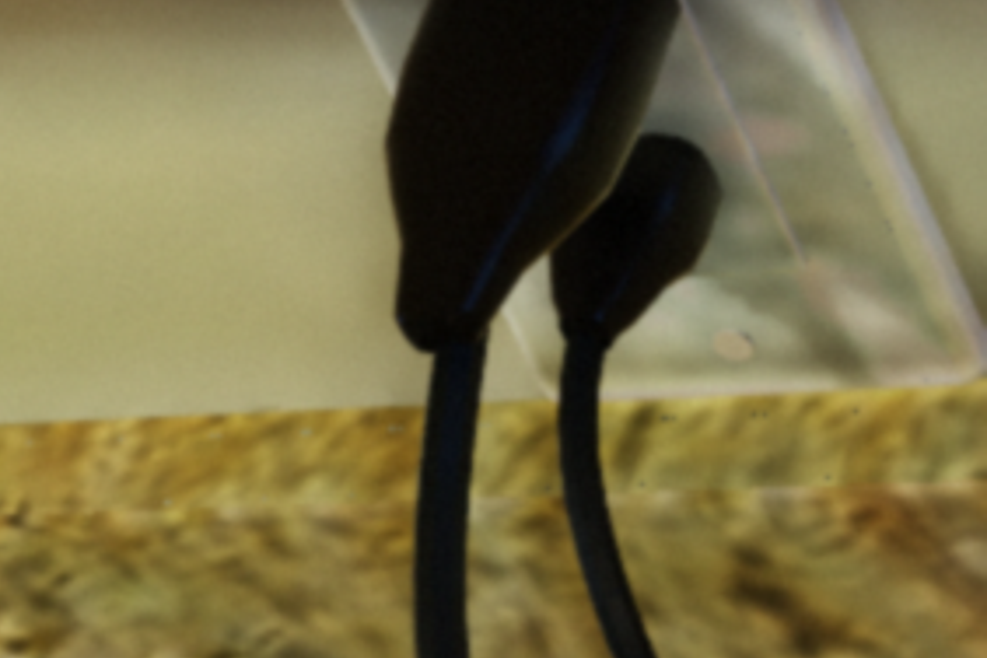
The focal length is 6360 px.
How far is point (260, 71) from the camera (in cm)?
88.8
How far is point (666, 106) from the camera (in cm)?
85.3
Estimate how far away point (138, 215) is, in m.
0.92
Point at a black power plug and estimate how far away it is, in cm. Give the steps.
Pixel: (484, 99)
Endpoints: (395, 96), (615, 180)
Size in pixels = √((615 - 395)² + (180 - 96)²) = 235 px
Actual size ≈ 3.1 cm
Depth = focal length · actual size / size in pixels = 6360 · 3.1 / 235 = 83.9 cm
